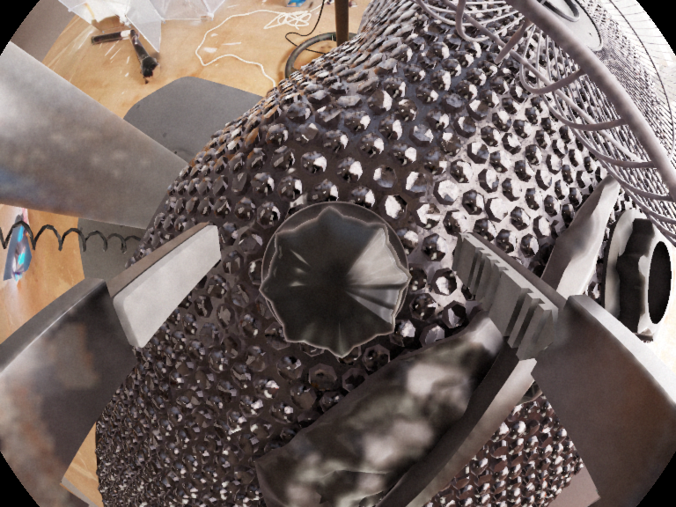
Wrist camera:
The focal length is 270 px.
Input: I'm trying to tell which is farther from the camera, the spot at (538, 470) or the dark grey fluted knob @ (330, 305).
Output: Looks like the spot at (538, 470).
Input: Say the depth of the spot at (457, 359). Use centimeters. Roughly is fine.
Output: About 8 cm from the camera.
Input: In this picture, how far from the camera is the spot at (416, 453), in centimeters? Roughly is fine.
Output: It's about 8 cm away.
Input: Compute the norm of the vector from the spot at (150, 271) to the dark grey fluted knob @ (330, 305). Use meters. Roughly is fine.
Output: 0.04 m
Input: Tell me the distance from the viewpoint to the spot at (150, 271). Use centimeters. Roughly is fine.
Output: The spot at (150, 271) sits about 5 cm away.
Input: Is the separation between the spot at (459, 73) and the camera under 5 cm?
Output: Nope
